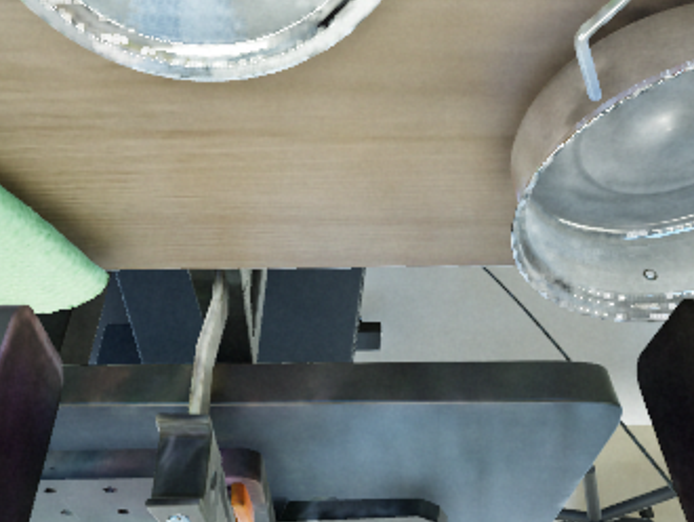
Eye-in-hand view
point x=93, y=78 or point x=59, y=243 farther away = point x=59, y=243
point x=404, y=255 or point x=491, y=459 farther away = point x=491, y=459
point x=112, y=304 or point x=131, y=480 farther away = point x=112, y=304
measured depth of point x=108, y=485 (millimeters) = 286
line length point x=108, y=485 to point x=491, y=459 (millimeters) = 159
